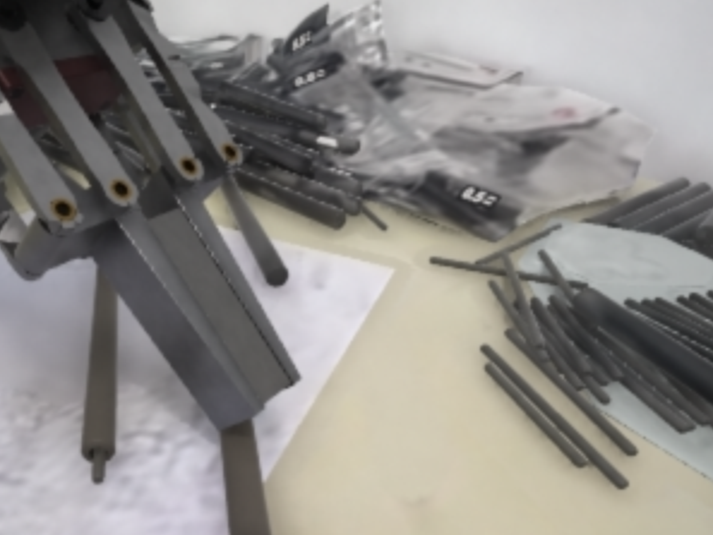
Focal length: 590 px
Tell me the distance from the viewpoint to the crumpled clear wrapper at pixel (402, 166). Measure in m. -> I'd estimate 0.399 meters.
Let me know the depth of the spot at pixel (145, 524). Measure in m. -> 0.141 meters.
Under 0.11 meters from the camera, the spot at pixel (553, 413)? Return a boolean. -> false
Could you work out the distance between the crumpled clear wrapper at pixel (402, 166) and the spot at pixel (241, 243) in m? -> roughly 0.135 meters
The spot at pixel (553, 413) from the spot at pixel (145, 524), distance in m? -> Roughly 0.139 meters in a straight line.
